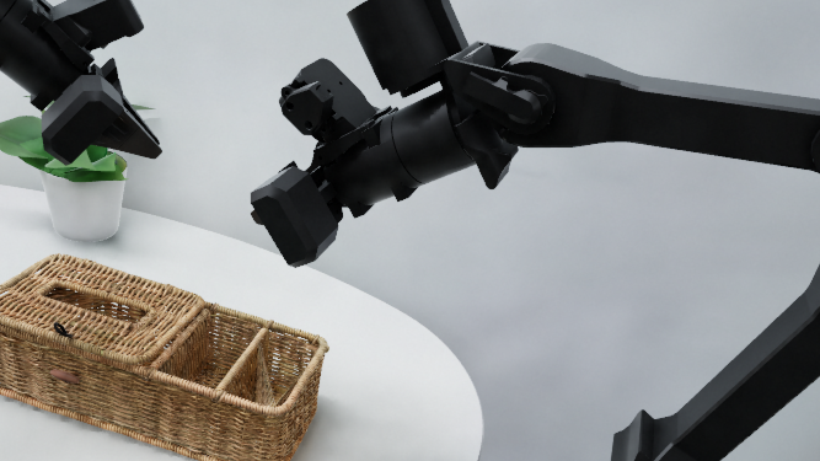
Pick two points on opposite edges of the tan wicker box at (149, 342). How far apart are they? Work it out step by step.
True size ≈ 15.9 cm
Opposite edges: (120, 433), (169, 284)
Apparent size = √((169 - 120)² + (433 - 284)²) = 157 px
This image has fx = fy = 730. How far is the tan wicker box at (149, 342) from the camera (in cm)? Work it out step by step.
Distance from the camera = focal length · true size / apparent size = 730 · 15.9 / 157 = 73.9 cm
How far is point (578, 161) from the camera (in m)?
1.03
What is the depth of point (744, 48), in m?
0.94
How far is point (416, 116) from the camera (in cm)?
50.2
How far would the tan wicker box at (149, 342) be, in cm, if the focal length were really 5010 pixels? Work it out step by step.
Distance from the camera = focal length · true size / apparent size = 5010 · 15.9 / 157 = 507.4 cm
